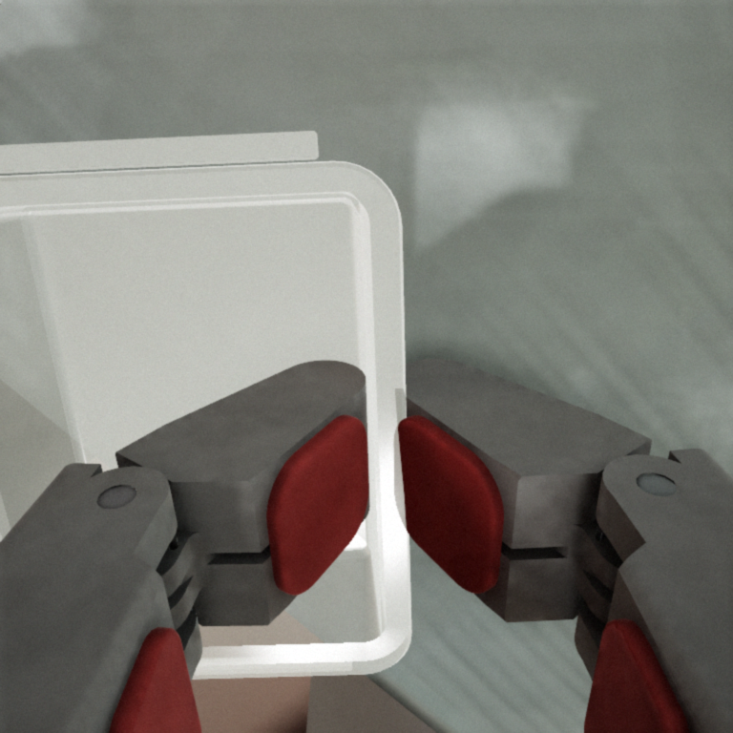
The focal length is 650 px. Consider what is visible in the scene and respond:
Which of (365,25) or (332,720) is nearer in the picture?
(365,25)

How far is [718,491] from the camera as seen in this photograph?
9.9 centimetres

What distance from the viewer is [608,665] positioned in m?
0.085

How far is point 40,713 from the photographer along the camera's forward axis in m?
0.069

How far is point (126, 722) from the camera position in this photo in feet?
0.234

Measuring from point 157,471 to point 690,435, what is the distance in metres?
0.139

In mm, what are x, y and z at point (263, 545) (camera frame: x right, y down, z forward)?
(-18, 32, 114)

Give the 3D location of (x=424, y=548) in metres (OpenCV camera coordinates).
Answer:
(0.012, 0.038, 0.135)

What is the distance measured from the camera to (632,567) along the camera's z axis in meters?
0.086

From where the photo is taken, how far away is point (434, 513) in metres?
0.127

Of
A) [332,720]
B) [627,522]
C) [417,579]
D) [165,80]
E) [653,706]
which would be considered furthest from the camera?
[332,720]

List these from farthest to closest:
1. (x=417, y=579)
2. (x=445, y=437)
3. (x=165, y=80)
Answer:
1. (x=417, y=579)
2. (x=165, y=80)
3. (x=445, y=437)

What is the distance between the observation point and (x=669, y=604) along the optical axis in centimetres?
8.0

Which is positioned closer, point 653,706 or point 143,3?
point 653,706

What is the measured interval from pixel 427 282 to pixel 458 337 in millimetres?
16

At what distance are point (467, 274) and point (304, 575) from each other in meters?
0.080

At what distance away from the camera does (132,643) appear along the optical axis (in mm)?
78

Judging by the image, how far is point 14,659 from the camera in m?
0.075

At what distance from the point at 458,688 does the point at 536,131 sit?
0.547 ft

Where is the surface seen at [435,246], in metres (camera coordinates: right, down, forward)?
(0.017, -0.029, 0.155)

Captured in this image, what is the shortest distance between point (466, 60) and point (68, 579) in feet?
0.413

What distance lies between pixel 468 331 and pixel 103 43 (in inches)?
4.15

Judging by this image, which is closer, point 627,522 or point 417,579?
point 627,522
